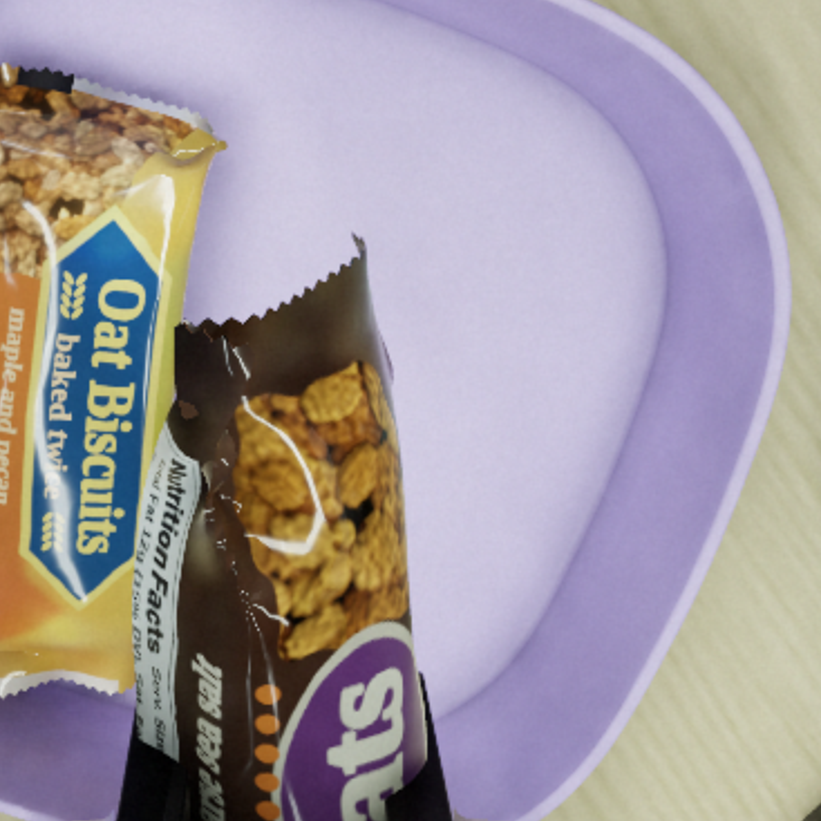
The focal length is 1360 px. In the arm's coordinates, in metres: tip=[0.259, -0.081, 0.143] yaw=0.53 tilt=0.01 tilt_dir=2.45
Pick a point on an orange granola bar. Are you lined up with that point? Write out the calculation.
Orange granola bar: at (74, 414)
Where the gripper would land: (279, 441)
Gap right in the picture: about -0.037 m
Gap up in the picture: about 0.016 m
Picture right, in the arm's axes = (cos(yaw), sin(yaw)) = (cos(0.53), sin(0.53)) = (0.863, 0.506)
Picture up, in the arm's axes = (-sin(yaw), cos(yaw)) = (-0.506, 0.863)
Move = gap right * picture right + gap up * picture up = -0.037 * (0.863, 0.506) + 0.016 * (-0.506, 0.863) = (-0.040, -0.005) m
Goal = tip + move = (0.259, -0.081) + (-0.040, -0.005) = (0.219, -0.086) m
Length of the move = sqrt((-0.040)^2 + (-0.005)^2) = 0.040 m
Lined up (within 0.02 m)? 0.040 >= 0.02, so no
